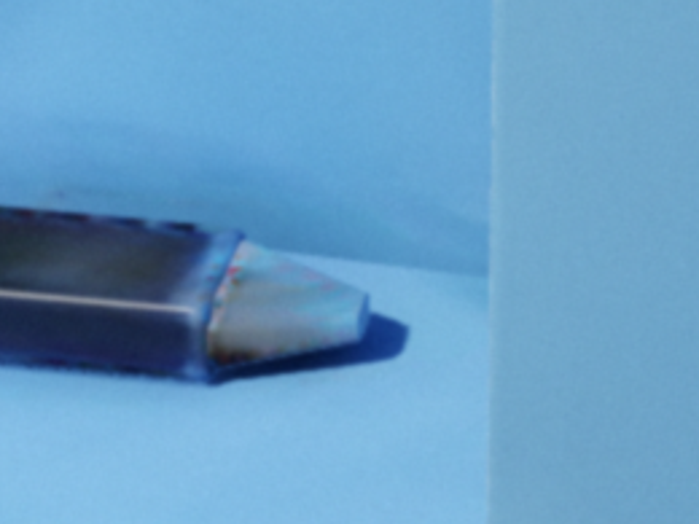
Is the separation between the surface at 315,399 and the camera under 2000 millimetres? yes
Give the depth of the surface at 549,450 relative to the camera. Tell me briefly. Close to 764 millimetres.
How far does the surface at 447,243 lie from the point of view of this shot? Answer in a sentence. It's about 828 millimetres away.
